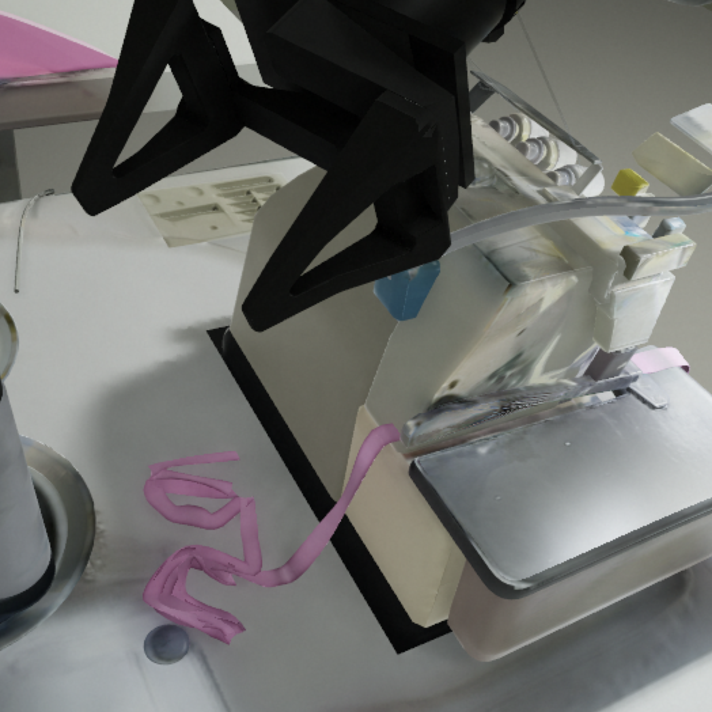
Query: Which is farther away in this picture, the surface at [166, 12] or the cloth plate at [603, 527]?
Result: The cloth plate at [603, 527] is further.
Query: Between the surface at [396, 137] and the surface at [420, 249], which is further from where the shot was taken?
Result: My answer is the surface at [420, 249].
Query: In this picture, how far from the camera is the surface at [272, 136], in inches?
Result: I'd estimate 13.9 inches.
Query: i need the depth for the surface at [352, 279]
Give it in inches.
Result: Its depth is about 11.8 inches.
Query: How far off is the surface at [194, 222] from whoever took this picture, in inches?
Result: It's roughly 33.0 inches from the lens.
